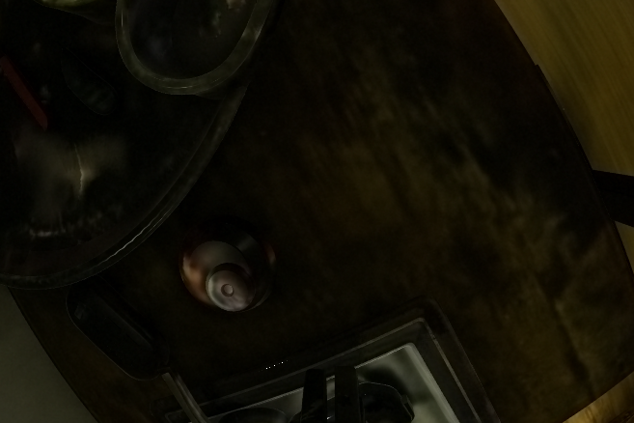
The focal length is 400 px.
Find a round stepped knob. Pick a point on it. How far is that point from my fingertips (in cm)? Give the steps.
Where the fingertips would meet: pixel (333, 387), depth ≈ 12.2 cm
Round stepped knob: pixel (241, 260), depth ≈ 16.2 cm
Ahead = object depth - fingertip depth = 16.2 - 12.2 = 4.0 cm
Right of the fingertips ≈ -4.0 cm
Down from the fingertips ≈ -3.6 cm
Straight-line distance = sqrt(ahead^2 + right^2 + down^2) = sqrt(4.0^2 + (-4.0)^2 + (-3.6)^2) = 6.7 cm
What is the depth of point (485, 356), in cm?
18.4
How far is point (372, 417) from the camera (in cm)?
16.7
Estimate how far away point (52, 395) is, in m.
0.185
